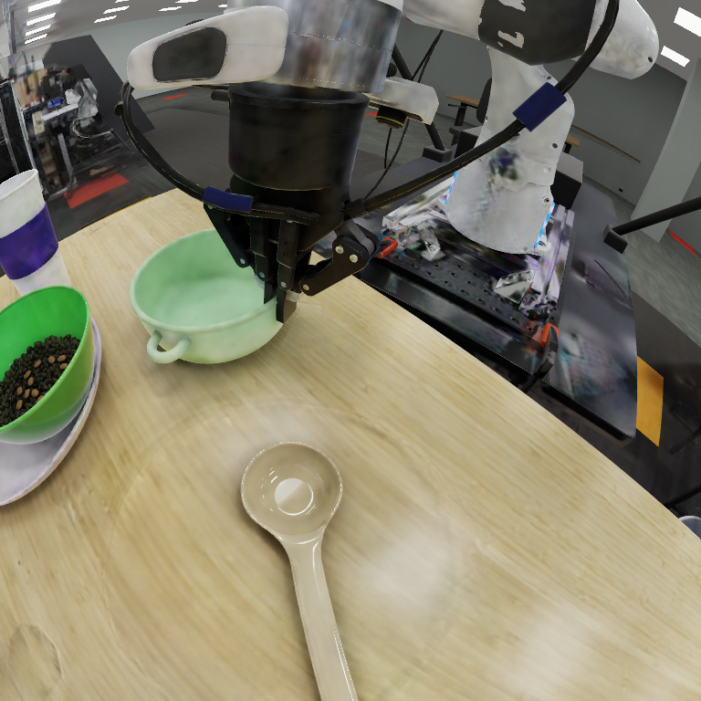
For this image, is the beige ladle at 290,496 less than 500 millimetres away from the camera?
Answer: Yes
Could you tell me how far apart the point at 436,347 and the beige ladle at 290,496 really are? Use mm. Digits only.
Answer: 195
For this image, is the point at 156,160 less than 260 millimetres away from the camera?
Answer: Yes
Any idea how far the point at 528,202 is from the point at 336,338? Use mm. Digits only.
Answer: 307
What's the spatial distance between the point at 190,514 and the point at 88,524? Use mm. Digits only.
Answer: 86
